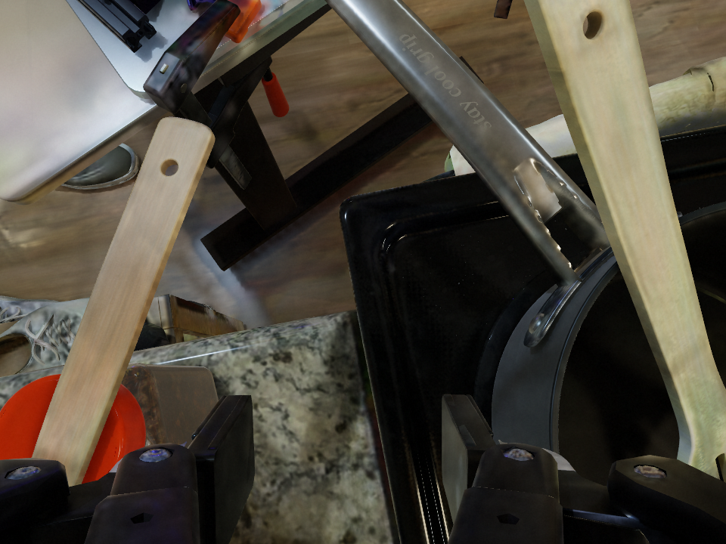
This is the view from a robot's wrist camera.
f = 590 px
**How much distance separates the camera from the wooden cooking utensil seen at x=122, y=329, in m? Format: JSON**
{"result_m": 0.239}

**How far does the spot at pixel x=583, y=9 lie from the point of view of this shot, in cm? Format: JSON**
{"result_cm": 16.0}

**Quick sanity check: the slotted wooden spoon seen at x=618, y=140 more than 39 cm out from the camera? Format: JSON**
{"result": false}

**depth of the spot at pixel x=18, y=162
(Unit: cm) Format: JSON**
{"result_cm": 47.6}

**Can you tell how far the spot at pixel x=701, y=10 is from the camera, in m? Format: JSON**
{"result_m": 1.348}

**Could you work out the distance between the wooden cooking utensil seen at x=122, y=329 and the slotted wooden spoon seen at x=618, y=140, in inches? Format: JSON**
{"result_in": 7.7}

